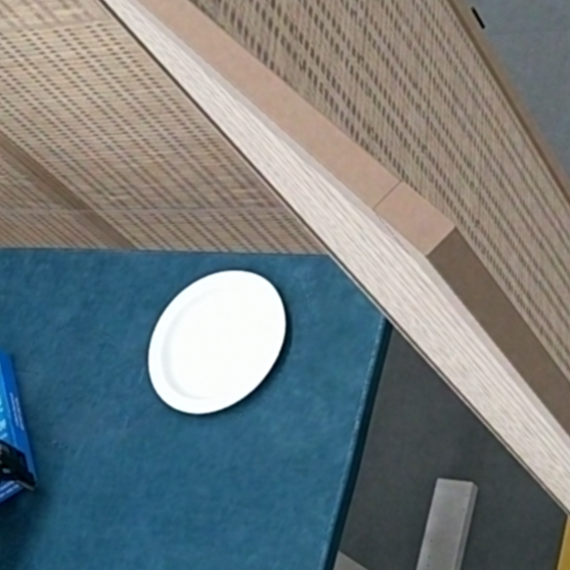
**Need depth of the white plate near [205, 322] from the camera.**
1.76 m.

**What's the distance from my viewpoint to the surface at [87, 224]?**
2.58 m.

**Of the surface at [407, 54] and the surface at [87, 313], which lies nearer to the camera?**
The surface at [407, 54].

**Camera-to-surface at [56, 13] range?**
1.90 m.

